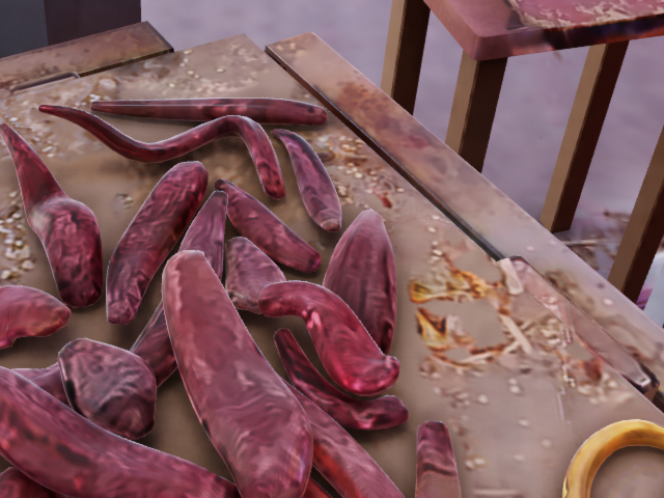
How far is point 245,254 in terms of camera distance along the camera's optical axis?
50.0 centimetres

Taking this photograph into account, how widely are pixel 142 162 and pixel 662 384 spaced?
28.4cm

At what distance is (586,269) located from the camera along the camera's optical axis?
556 millimetres

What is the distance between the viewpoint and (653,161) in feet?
3.90

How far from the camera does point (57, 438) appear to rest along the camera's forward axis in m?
0.39

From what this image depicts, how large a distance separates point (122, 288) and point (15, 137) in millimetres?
118

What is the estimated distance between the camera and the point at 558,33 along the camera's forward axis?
3.136ft

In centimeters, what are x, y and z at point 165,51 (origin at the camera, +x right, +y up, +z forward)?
(-10.6, 12.6, 67.2)

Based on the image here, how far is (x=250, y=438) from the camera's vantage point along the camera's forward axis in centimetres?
39.8

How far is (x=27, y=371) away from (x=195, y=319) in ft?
0.24

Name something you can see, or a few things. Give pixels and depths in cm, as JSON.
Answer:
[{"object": "big chili", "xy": [256, 406], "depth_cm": 41.4}, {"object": "pointed red vegetable", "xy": [73, 221], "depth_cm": 48.7}, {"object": "long curved chili", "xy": [191, 137], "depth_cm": 56.2}, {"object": "dried red chili", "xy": [189, 185], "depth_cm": 52.6}]

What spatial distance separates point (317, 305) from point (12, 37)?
0.44m

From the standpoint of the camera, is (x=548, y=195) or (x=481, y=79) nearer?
(x=481, y=79)

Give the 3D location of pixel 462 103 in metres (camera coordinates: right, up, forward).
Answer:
(0.124, 0.139, 1.009)

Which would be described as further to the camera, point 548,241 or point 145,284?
point 548,241

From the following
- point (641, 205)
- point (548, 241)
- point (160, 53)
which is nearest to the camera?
point (548, 241)

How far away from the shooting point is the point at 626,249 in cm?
127.0

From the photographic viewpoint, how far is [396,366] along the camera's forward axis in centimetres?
43.4
